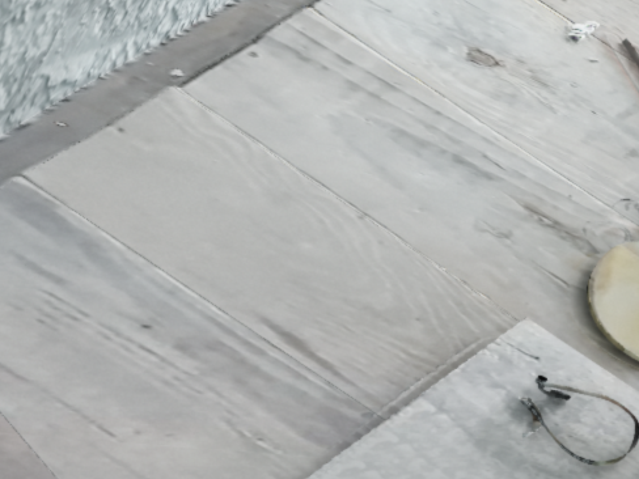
depth to pixel (542, 475) (m): 3.36
depth to pixel (221, 93) (m): 3.68
depth to pixel (530, 101) (m): 3.78
depth to pixel (470, 51) (m): 3.81
